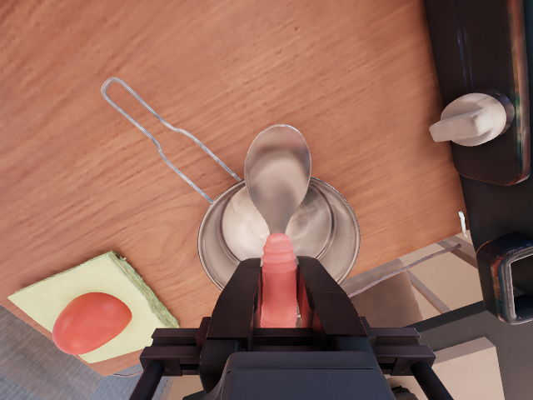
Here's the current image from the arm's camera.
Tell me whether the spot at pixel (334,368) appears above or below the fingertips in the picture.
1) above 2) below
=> 2
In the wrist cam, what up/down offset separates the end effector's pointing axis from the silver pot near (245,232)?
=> 0.004 meters up
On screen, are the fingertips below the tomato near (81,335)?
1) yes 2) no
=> 2
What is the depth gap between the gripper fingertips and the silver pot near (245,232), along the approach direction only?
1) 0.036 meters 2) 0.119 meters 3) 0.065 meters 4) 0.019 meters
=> 1
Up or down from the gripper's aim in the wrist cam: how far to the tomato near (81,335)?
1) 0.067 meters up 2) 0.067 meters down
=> 2
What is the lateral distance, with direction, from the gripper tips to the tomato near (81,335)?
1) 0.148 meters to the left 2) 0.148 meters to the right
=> 1
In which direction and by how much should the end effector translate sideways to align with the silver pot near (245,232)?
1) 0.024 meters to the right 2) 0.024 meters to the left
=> 2
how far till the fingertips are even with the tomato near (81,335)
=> 0.006 meters
